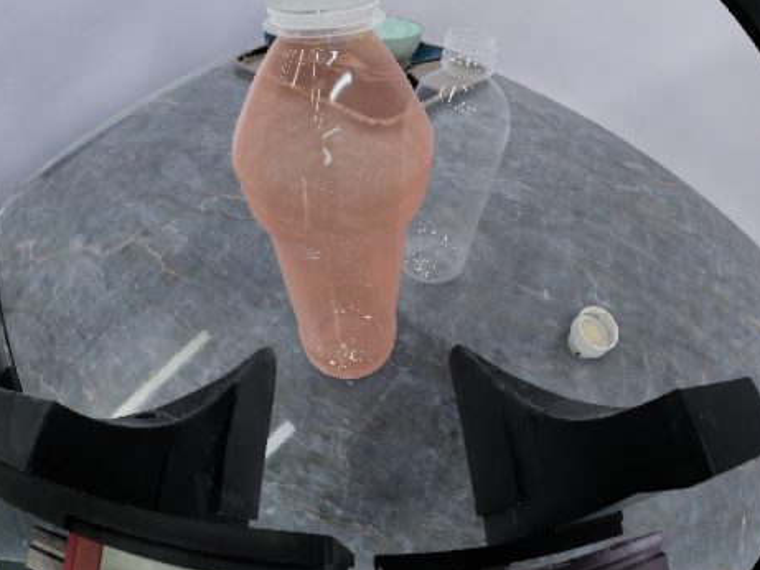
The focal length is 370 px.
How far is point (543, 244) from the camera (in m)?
0.30
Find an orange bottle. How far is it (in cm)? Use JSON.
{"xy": [342, 200], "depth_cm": 9.7}
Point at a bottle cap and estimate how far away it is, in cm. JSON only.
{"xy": [592, 327], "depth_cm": 23.7}
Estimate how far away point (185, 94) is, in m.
0.46
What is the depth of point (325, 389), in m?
0.23
